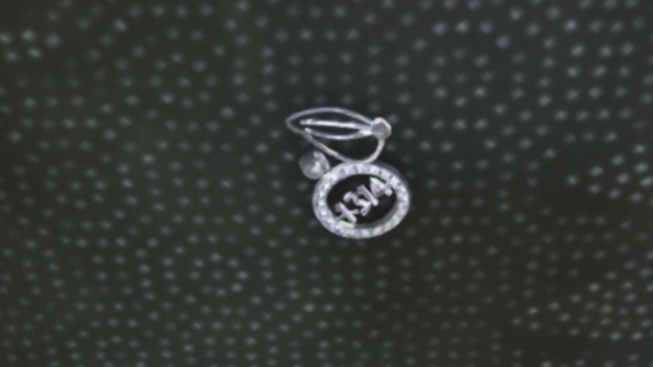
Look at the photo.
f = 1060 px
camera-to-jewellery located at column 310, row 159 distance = 14 cm.
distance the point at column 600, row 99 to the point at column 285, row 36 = 4 cm.
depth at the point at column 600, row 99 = 13 cm.
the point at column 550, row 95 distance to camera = 13 cm.
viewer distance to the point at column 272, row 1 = 13 cm.
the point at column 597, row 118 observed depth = 14 cm.
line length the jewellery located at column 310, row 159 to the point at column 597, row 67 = 4 cm.
